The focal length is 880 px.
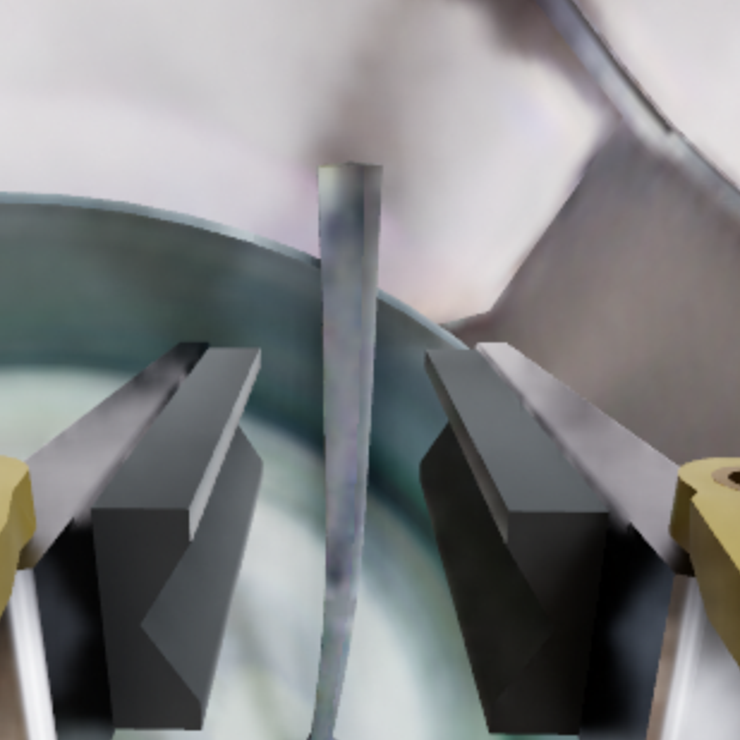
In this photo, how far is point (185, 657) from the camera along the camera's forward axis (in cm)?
7.0

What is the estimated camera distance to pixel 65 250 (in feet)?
0.472

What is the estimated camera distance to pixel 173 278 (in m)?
0.149

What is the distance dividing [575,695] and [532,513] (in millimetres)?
17

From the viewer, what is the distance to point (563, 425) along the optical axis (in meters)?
0.087

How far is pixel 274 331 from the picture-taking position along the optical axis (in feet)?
0.510

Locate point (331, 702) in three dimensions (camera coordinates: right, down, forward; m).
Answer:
(-0.009, 0.073, 0.181)

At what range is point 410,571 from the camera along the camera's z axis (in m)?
0.183

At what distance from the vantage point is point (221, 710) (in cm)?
18.8

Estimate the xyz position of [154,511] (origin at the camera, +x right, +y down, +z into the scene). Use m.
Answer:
(-0.017, 0.011, 0.065)

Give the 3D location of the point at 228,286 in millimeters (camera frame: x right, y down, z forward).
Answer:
(-24, -13, 151)

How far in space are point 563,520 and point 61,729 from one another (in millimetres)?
39

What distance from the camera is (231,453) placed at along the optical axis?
12.0 cm

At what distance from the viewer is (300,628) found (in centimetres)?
18.7
